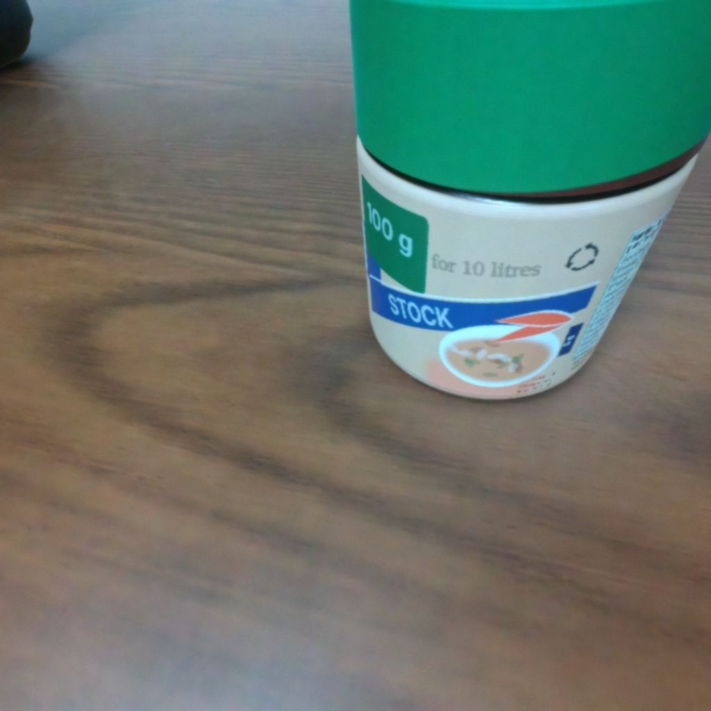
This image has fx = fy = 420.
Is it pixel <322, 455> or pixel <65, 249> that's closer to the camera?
Pixel <322, 455>.
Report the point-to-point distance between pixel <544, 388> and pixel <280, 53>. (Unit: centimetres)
About 35 cm.
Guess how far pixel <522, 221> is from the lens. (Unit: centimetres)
About 7 cm.
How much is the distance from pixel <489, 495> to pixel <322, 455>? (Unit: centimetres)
About 4 cm.
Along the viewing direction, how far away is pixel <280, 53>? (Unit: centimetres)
About 34 cm.
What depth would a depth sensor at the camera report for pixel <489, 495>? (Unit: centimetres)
About 10 cm.
